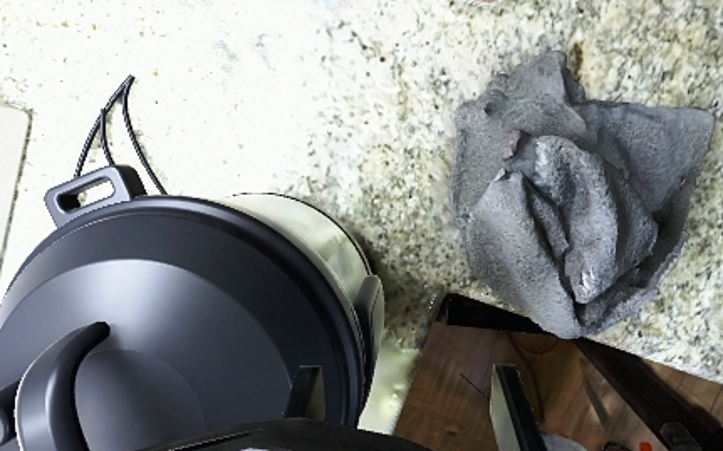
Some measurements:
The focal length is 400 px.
Operator: depth of the gray towel at (592, 250)
Robot: Somewhere near 348 millimetres.
Operator: Roughly how far is the gray towel at (592, 250) from the point at (611, 413) in the actual scene?
Robot: Estimated: 1353 millimetres.
Operator: Work out how far the point at (693, 359) is from the camera's viewpoint.
Robot: It's roughly 448 millimetres from the lens.
Operator: Quick one: depth of the point at (619, 148)?
Robot: Roughly 411 millimetres.
Operator: Of the point at (277, 324) and the point at (327, 49), which sits deeper in the scene?
Robot: The more distant is the point at (327, 49).
